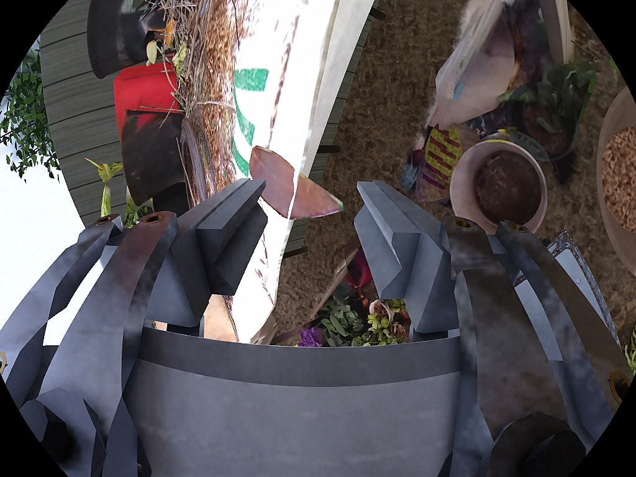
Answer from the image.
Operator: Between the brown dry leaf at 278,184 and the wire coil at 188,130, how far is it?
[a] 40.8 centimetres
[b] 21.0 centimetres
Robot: b
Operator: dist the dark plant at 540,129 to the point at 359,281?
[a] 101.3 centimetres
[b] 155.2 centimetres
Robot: a
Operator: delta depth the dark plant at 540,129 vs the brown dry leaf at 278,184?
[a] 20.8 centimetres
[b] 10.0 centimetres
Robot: a
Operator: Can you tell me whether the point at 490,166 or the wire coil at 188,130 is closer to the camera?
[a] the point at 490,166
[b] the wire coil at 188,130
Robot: b
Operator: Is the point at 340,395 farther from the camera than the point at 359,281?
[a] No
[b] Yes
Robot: a
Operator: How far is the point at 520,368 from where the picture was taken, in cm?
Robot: 1.4 centimetres
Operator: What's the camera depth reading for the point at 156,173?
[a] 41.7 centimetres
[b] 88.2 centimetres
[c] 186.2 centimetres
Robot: a
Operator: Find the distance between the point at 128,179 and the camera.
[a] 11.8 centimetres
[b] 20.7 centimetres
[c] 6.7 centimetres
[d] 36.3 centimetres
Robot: d
